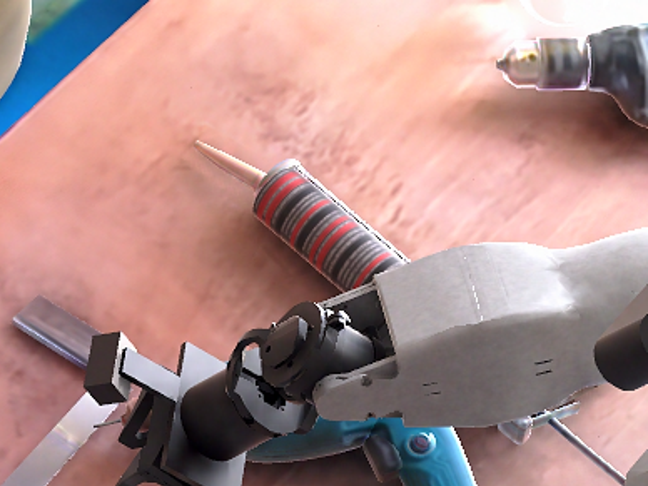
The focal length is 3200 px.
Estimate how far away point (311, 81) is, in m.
2.561
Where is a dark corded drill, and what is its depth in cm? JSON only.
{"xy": [545, 65], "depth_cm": 251.1}
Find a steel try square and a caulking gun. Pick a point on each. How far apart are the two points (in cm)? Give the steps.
Steel try square: at (45, 460), depth ≈ 235.2 cm
Caulking gun: at (331, 253), depth ≈ 241.1 cm
Gap across the image ≈ 26.2 cm
Depth gap = 241.1 - 235.2 = 5.9 cm
Straight-line distance = √(gap across the image² + depth gap²) = √(26.2² + 5.9²) = 26.9 cm
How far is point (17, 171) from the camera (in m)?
2.504
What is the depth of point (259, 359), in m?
2.172
